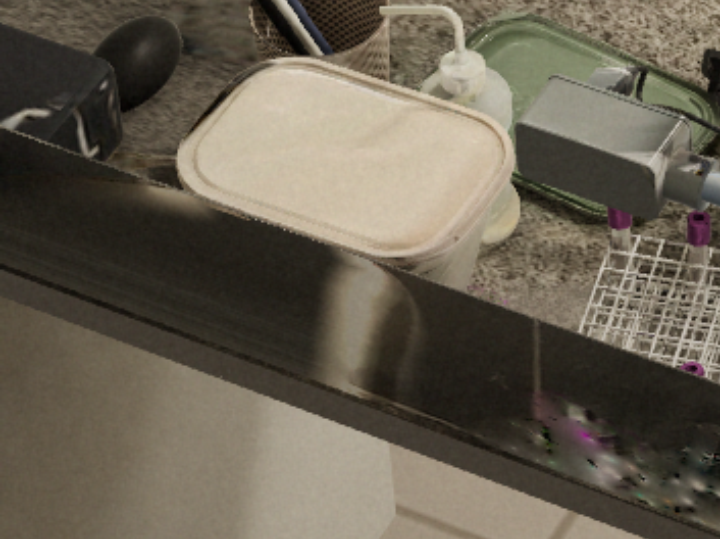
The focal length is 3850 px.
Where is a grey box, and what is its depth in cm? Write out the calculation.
Pixel: (574, 150)
Edge pixels: (519, 118), (705, 180)
Apparent span = √((705 − 519)² + (180 − 118)²) = 196 px
Actual span ≈ 12.0 cm
Depth = focal length × actual span ÷ apparent span = 3850 × 12.0 ÷ 196 = 235.7 cm
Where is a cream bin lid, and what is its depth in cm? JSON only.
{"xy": [341, 172], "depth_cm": 253.0}
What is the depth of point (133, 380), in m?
3.04
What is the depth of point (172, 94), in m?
2.80
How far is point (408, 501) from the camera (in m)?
3.64
